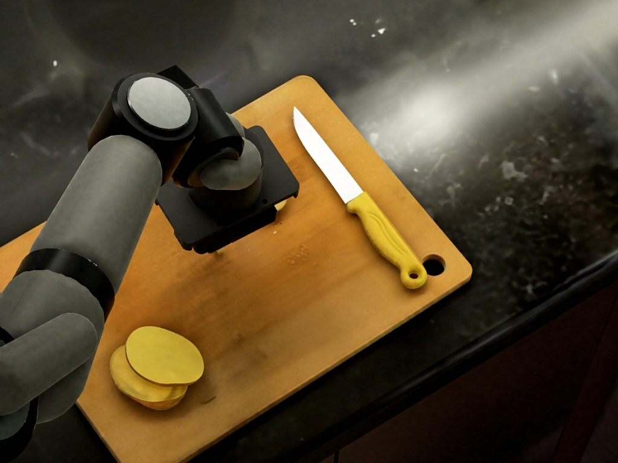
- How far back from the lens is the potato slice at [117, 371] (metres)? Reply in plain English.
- 1.47 meters from the camera.
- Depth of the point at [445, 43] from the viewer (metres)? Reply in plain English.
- Approximately 1.67 meters.
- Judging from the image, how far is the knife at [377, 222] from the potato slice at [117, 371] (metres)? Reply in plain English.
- It comes to 0.25 meters.
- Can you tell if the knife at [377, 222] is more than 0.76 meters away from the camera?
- Yes.
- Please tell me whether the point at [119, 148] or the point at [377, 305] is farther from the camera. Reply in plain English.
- The point at [377, 305] sits farther back.
